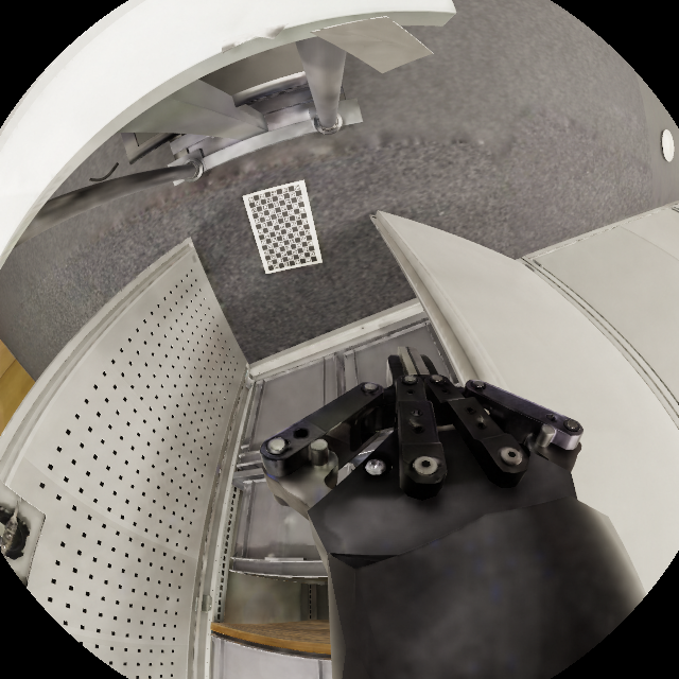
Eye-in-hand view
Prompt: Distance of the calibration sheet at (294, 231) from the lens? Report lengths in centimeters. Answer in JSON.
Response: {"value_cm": 87.1}

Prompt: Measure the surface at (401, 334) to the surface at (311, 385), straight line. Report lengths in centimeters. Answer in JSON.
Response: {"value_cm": 38.6}

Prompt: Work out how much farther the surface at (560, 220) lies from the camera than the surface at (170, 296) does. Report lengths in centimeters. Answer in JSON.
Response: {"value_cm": 12.8}

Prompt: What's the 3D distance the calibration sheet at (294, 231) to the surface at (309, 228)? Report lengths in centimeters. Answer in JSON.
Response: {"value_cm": 5.2}

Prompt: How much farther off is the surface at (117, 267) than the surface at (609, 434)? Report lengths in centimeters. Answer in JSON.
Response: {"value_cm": 70.3}

